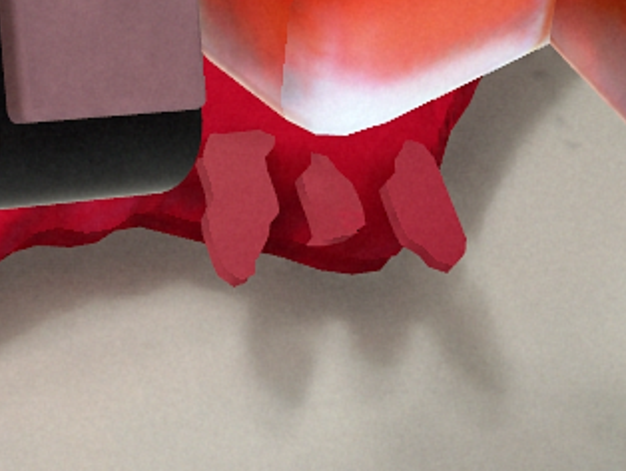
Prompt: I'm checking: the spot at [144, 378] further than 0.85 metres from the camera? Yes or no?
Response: no

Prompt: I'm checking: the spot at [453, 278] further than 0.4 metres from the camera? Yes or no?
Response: yes

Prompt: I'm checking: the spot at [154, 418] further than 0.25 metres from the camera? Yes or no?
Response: yes

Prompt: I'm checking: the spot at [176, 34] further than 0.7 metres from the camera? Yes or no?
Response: no

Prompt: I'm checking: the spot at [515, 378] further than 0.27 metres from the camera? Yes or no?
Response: yes

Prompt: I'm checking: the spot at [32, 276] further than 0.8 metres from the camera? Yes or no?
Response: no

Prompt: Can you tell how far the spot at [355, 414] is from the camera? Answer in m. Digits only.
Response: 0.472

